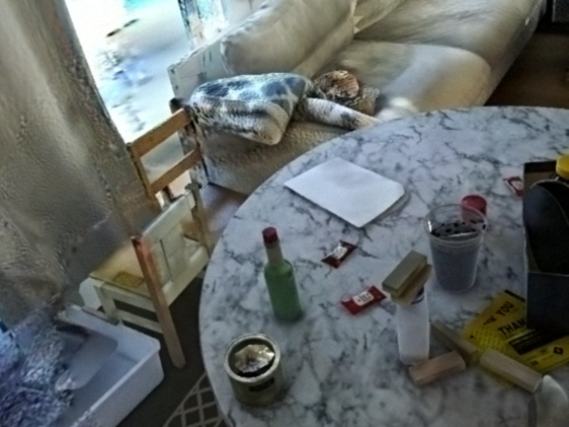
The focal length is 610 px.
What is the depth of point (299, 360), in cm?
94.2
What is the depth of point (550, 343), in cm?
88.0
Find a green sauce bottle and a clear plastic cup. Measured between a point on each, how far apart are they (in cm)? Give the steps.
Green sauce bottle: at (275, 283), depth ≈ 96.4 cm
Clear plastic cup: at (455, 276), depth ≈ 97.0 cm
Difference across the image ≈ 28.5 cm
Depth difference = 97.0 - 96.4 = 0.6 cm
Straight-line distance = √(difference across the image² + depth difference²) = √(28.5² + 0.6²) = 28.5 cm
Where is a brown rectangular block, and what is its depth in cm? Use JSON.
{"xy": [412, 259], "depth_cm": 84.8}
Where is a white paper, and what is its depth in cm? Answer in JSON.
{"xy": [324, 183], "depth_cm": 129.5}
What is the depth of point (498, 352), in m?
0.865
